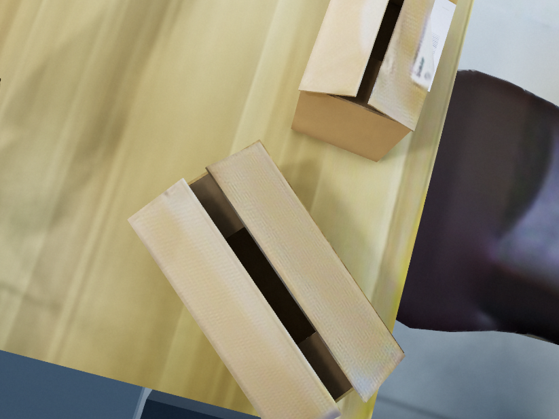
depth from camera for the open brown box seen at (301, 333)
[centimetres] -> 48.2 cm.
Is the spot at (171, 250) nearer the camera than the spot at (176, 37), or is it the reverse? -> The spot at (171, 250).
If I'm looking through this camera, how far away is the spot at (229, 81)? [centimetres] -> 50.3 cm.
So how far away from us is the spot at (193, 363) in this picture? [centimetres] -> 47.4 cm.
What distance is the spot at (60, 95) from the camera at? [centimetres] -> 48.8 cm.
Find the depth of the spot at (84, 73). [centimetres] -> 49.2 cm.
